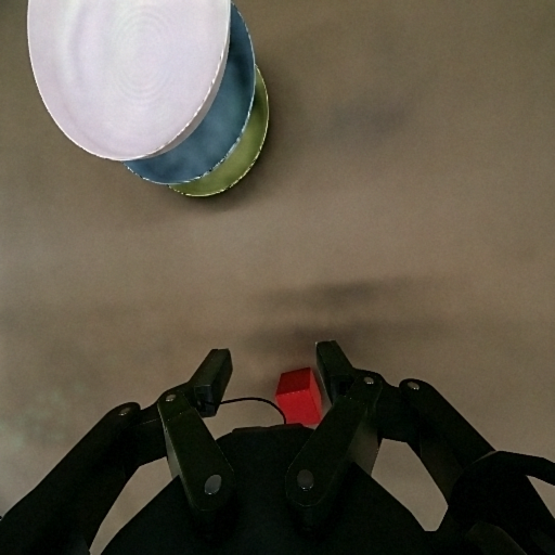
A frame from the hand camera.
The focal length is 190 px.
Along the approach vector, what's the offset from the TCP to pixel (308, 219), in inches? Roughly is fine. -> about 4 inches
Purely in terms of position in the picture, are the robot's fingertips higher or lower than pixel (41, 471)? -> higher
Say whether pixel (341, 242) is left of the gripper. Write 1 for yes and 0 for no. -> 0
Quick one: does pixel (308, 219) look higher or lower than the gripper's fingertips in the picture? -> higher
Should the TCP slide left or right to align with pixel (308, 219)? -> right
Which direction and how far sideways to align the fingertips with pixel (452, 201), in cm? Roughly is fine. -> 21 centimetres to the right
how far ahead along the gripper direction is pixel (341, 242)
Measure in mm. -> about 98 millimetres
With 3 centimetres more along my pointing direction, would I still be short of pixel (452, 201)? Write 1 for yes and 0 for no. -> 1
